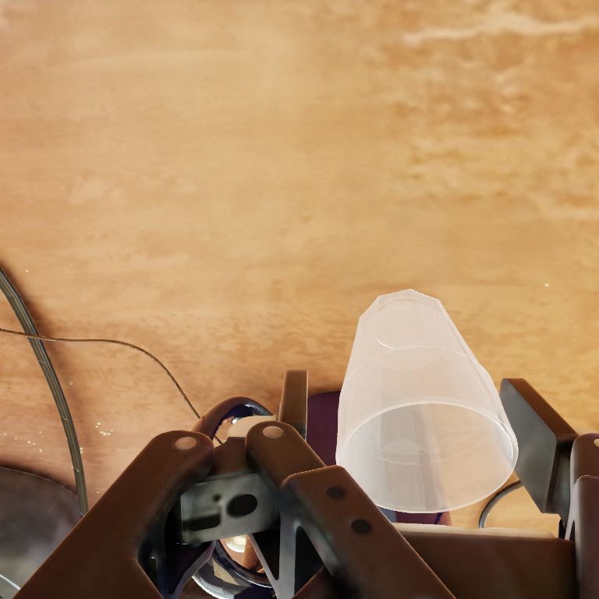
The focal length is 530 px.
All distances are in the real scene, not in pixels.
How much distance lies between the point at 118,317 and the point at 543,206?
15.9cm

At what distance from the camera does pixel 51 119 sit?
0.164 meters

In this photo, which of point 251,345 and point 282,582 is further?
point 251,345

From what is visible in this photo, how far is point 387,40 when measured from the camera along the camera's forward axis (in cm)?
14.6

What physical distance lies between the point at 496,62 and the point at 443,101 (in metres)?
0.017

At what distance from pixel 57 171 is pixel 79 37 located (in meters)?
0.044

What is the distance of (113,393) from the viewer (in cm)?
23.3

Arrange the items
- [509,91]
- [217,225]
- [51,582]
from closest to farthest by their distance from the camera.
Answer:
1. [51,582]
2. [509,91]
3. [217,225]

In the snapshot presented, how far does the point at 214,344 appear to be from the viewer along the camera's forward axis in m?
0.213

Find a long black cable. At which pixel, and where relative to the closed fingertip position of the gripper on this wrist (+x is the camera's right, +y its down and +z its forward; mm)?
[66,416], offset (-131, 20, 58)

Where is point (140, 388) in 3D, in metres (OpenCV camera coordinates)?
(-0.069, 0.039, 0.230)

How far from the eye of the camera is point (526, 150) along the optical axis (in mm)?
161

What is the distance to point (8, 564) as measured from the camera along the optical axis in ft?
0.781

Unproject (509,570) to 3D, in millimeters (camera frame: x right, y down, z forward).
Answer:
(33, 43, 83)

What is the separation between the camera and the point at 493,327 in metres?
0.201

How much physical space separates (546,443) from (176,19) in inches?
5.85

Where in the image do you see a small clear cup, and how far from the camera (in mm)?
(412, 377), 143 mm

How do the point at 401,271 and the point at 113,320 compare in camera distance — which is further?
the point at 113,320

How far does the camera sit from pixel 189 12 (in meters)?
0.145
